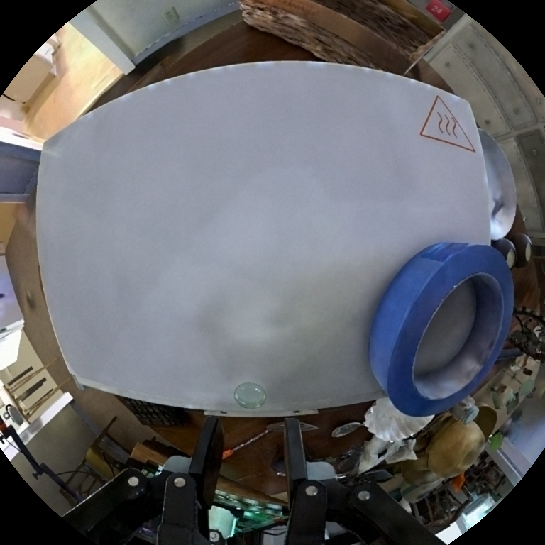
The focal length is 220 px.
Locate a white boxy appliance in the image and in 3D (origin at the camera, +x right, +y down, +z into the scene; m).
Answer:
(157, 188), at (-0.060, -0.044, 0.099)

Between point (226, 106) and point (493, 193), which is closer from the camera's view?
point (226, 106)

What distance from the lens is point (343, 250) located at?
4.10 inches

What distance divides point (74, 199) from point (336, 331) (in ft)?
0.594

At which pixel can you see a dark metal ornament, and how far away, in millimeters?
[514, 336], 201 millimeters

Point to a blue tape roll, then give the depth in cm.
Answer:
(389, 335), 9.0 cm

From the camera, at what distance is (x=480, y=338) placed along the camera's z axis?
101 mm

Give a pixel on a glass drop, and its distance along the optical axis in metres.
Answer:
[251, 395], 0.112 metres

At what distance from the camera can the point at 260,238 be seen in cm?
10.4

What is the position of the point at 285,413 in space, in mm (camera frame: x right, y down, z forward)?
(21, 230, 314)

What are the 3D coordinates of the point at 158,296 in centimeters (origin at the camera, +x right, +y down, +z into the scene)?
(-6.2, 1.3, 10.9)

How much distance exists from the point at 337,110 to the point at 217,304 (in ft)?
0.391

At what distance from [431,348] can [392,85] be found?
16.7cm

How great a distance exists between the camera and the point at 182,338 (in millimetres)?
114

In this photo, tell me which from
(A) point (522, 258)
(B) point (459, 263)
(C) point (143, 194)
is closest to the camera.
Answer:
(B) point (459, 263)

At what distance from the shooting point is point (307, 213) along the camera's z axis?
101 millimetres

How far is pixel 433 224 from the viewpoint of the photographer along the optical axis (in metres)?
0.101

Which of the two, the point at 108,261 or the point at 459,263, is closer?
the point at 459,263

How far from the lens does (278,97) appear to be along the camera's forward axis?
0.091 m

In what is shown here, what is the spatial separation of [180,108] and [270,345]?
139mm

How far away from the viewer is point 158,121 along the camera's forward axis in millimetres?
92
